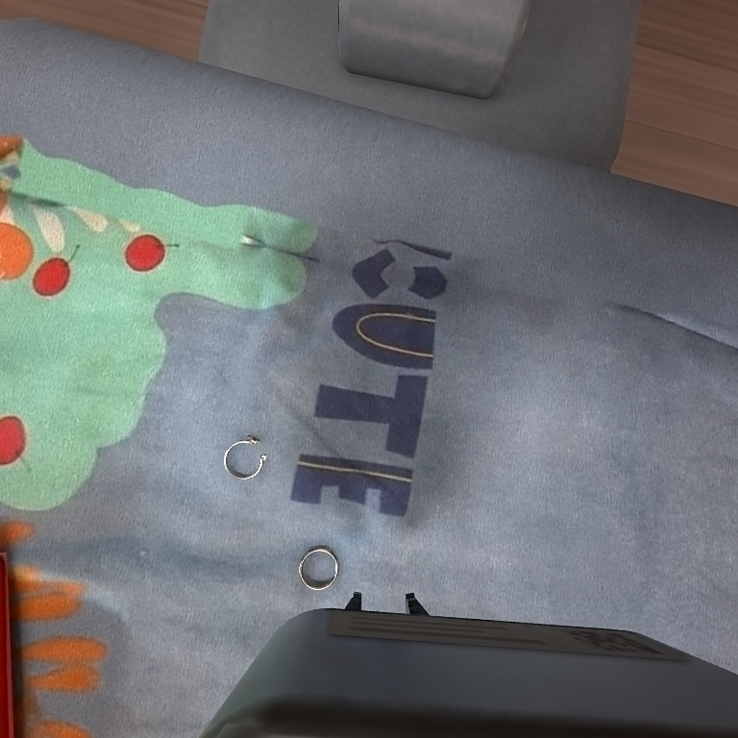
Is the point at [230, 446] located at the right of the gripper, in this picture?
No.

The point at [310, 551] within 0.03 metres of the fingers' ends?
No.

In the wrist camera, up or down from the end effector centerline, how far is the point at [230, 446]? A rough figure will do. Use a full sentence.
The tool-frame vertical offset from the gripper line to the point at [230, 446] comes out to 0.06 metres up.

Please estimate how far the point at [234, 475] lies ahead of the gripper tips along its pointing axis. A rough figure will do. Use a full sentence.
Along where the gripper points, the separation between its tips and the point at [234, 475] is 0.04 metres.

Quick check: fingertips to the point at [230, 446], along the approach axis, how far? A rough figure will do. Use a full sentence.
Moving straight along its axis, the tool tip reaches the level of the point at [230, 446] after 0.04 metres.

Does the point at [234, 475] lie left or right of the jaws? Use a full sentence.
To center on the point at [234, 475], the arm must translate left.

